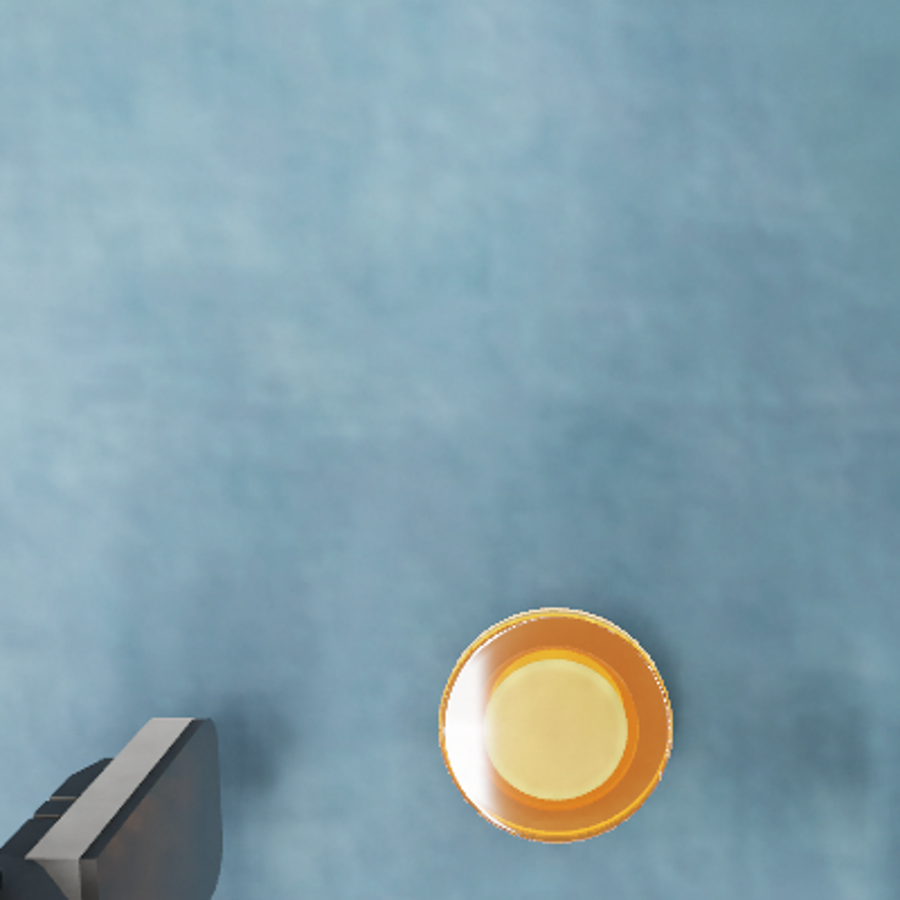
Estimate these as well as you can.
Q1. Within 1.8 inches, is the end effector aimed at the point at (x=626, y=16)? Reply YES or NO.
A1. NO

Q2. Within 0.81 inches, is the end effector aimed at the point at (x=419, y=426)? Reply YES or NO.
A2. NO

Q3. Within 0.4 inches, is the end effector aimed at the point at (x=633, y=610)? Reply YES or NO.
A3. NO

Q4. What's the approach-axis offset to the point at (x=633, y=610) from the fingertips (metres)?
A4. 0.006 metres

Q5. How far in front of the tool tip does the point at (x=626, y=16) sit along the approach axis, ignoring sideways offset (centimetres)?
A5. 1.2 centimetres

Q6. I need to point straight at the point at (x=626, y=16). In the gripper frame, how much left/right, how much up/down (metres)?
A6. right 0.007 metres, up 0.094 metres

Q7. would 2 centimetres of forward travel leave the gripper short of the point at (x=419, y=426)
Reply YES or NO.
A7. NO

